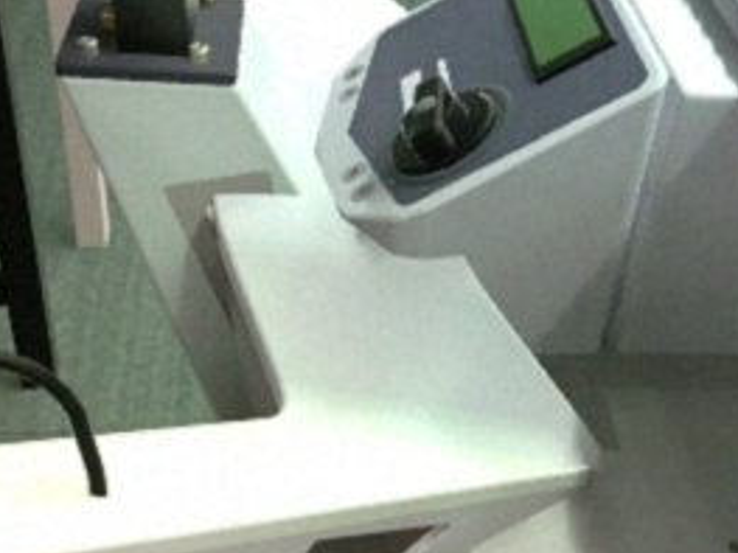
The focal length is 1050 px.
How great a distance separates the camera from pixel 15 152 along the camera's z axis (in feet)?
3.712

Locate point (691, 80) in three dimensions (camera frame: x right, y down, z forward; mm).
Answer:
(116, -70, 373)

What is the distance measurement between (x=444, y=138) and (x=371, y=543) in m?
0.169

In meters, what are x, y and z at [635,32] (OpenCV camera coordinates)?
(0.101, -0.091, 0.395)

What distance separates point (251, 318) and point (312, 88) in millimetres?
142

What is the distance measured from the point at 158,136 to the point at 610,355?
7.87 inches

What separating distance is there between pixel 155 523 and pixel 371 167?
0.204m

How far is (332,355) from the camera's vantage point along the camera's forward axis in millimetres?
395

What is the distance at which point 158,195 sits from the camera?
42.5 centimetres

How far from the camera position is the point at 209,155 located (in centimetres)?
41.9

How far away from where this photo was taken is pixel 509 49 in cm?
43.6

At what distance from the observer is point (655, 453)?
0.390 m

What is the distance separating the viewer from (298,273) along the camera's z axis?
1.328 ft

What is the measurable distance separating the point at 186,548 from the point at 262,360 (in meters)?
0.144

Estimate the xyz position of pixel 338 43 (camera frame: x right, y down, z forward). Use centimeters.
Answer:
(-1.5, -12.9, 60.4)

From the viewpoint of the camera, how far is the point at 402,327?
0.394 metres

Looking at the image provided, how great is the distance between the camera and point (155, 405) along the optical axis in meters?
1.312
